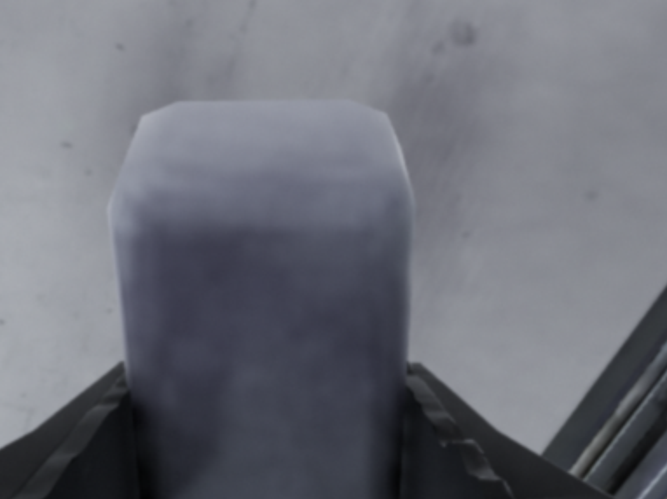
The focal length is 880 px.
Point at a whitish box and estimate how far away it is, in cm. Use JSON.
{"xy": [231, 463], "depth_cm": 12.3}
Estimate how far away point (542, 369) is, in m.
0.299
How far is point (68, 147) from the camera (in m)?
0.251
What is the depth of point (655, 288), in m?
0.282
